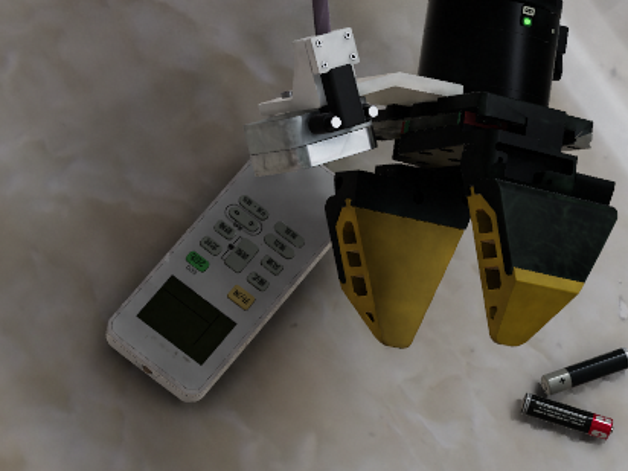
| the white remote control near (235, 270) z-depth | 1.39 m. |
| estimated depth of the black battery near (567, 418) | 1.39 m. |
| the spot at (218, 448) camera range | 1.38 m. |
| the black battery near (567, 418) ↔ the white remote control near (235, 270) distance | 0.17 m. |
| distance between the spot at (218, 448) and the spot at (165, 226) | 0.11 m. |
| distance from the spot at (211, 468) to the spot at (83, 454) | 0.06 m. |
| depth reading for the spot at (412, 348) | 1.41 m. |
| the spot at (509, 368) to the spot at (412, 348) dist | 0.05 m. |
